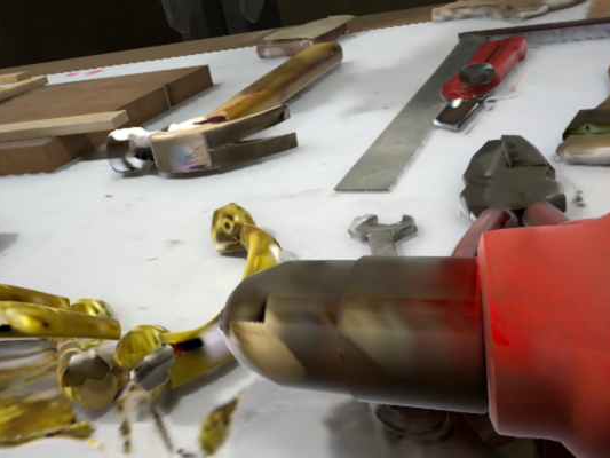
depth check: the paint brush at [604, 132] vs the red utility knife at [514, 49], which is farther red utility knife
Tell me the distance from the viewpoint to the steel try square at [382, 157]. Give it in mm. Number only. 336
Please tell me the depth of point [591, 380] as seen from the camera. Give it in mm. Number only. 107
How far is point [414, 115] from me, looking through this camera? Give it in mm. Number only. 392
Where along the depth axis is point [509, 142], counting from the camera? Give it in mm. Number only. 298
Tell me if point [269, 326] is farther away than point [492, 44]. no
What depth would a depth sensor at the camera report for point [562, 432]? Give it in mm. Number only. 117
